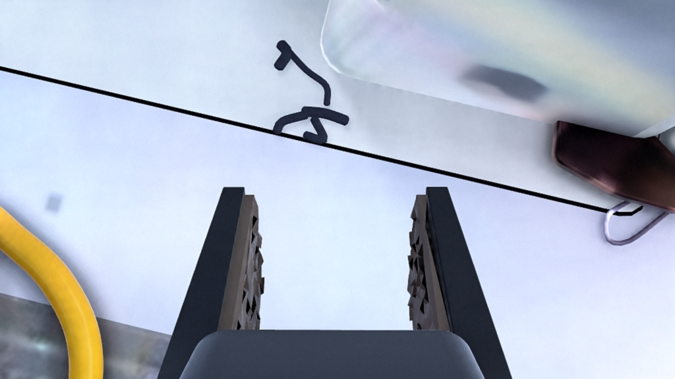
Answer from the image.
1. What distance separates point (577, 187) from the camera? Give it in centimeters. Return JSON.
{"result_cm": 27.4}
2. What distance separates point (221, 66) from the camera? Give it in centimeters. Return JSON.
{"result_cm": 28.3}
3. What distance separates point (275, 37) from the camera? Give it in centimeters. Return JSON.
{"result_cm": 28.4}
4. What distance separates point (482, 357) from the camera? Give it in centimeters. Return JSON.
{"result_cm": 10.9}
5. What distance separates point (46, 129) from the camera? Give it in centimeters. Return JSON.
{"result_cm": 28.1}
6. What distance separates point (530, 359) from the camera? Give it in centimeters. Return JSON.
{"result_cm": 26.7}
